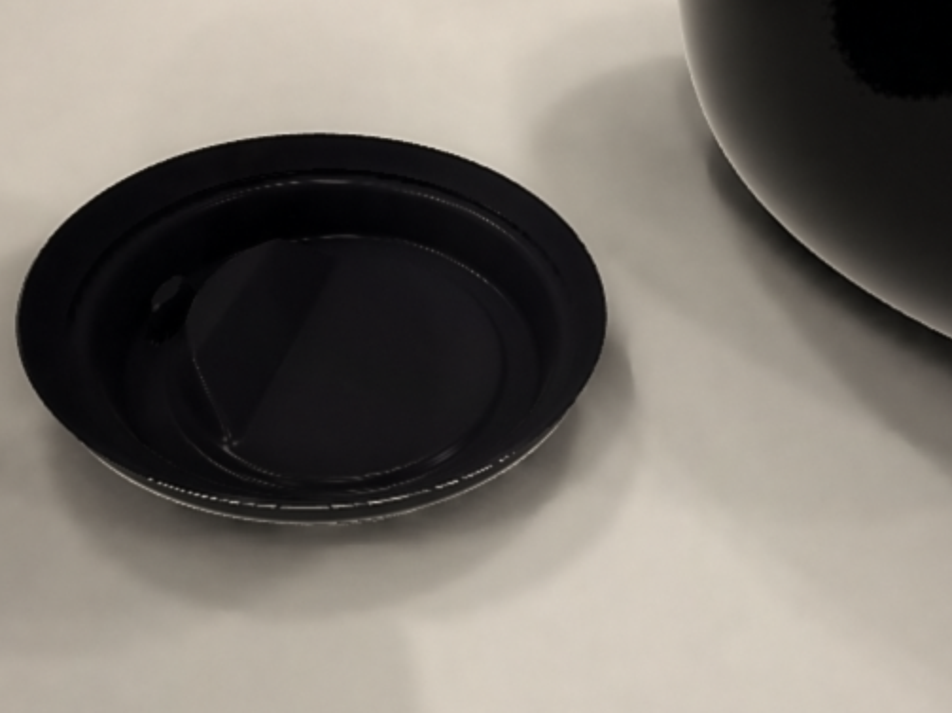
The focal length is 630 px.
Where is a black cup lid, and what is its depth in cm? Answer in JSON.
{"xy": [212, 290], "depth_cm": 10.2}
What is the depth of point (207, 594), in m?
0.079
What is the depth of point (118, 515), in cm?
8.4
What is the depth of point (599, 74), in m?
0.216
